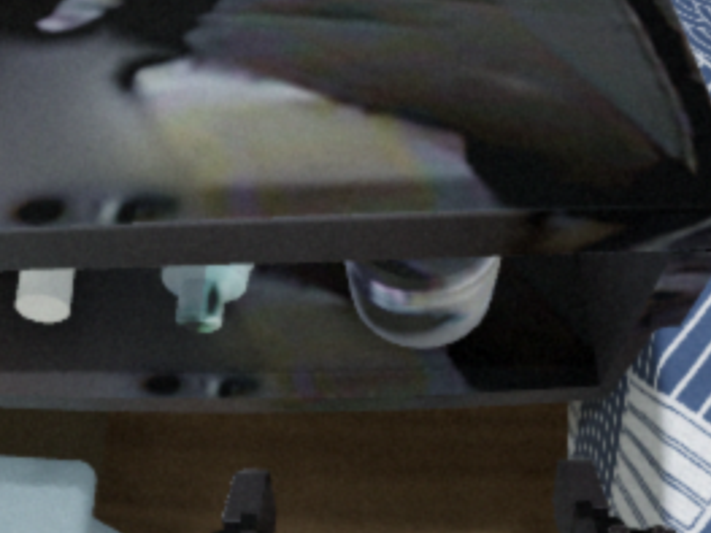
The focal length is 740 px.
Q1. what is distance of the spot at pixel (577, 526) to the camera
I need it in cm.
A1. About 15.1 cm

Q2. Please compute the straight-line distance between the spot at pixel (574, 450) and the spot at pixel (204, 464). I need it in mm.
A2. About 739 mm

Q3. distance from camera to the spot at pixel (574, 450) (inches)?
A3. About 13.8 in

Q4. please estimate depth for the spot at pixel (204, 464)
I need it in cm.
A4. About 99.2 cm

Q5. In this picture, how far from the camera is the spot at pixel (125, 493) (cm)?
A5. About 97.4 cm

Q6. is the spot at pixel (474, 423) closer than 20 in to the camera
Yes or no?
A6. No

